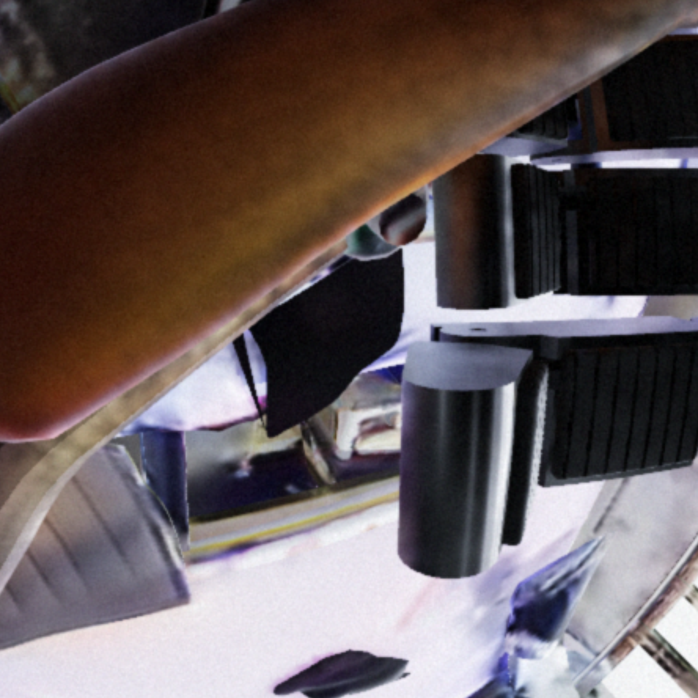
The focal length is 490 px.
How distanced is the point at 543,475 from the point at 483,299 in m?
0.03

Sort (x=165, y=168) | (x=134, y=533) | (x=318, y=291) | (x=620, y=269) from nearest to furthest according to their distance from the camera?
(x=165, y=168)
(x=620, y=269)
(x=318, y=291)
(x=134, y=533)

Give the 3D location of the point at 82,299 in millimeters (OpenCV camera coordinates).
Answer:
(-24, -4, 39)

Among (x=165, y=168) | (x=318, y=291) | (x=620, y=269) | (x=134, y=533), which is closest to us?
(x=165, y=168)

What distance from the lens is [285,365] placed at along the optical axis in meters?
0.29

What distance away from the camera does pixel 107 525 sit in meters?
0.29

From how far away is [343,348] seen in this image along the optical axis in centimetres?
29.9

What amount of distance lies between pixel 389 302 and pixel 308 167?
258 millimetres

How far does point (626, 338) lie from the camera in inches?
2.70

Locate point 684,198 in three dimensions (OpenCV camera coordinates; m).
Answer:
(0.063, -0.026, 0.074)

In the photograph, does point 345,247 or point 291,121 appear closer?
point 291,121

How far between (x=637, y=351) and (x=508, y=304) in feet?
0.07

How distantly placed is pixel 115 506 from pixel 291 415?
13.2cm

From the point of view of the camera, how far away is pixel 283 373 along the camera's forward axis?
29.0cm

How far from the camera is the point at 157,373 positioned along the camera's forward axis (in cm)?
8.2

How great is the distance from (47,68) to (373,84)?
84mm

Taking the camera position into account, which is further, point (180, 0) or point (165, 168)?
point (180, 0)

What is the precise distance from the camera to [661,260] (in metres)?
0.08

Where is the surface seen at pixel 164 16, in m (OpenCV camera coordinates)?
(-0.040, -0.070, 0.083)

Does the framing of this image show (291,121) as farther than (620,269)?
No

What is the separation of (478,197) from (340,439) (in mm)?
1180

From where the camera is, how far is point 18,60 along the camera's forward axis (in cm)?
7.4

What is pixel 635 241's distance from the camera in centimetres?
8.0
